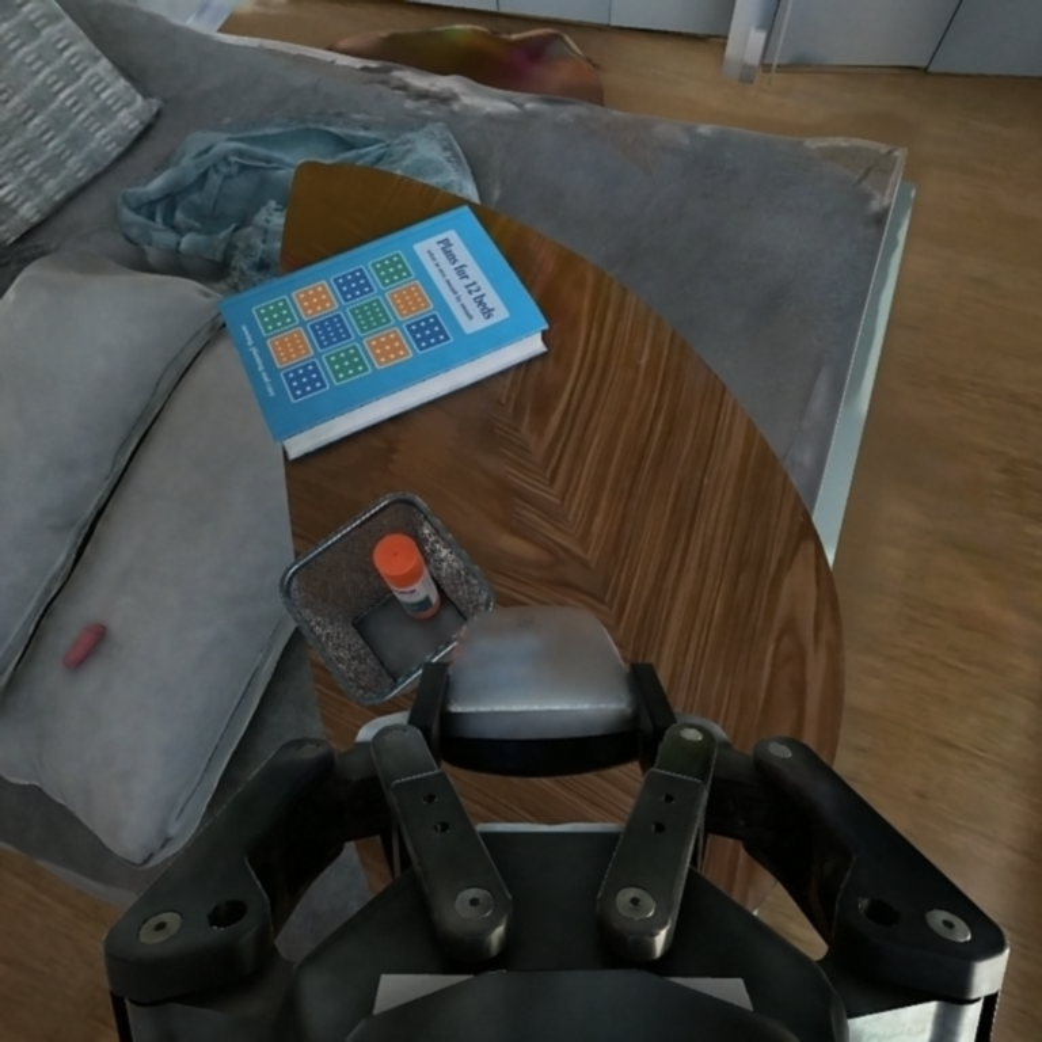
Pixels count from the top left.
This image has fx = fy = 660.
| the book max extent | 234mm |
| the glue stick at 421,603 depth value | 446mm |
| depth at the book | 533mm |
